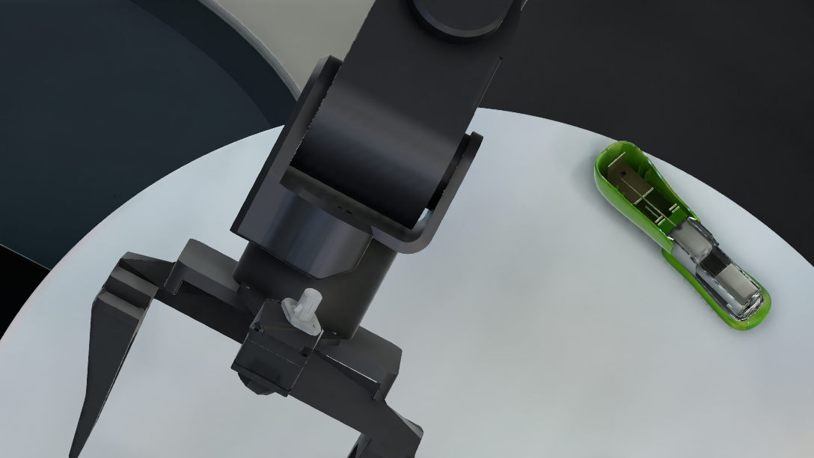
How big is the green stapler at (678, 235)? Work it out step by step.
Real size: about 11.7 cm
Endpoints: (602, 151), (758, 324)
Size in the image = sqrt((758 - 602)^2 + (324 - 151)^2) = 233 px
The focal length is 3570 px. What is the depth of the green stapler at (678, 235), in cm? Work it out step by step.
Depth = focal length * real size / size in the image = 3570 * 11.7 / 233 = 179.3 cm
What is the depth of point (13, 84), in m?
2.365
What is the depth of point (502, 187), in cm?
179.0
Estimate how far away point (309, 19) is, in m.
2.410
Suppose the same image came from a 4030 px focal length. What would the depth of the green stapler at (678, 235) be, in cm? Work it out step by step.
Depth = focal length * real size / size in the image = 4030 * 11.7 / 233 = 202.4 cm
